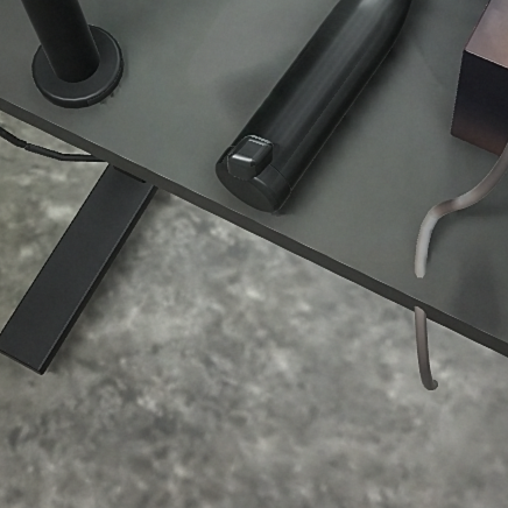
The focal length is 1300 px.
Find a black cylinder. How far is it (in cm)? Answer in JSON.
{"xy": [269, 181], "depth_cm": 65.2}
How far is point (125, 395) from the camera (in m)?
1.634
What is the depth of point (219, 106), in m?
0.715
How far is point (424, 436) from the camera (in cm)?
159.1
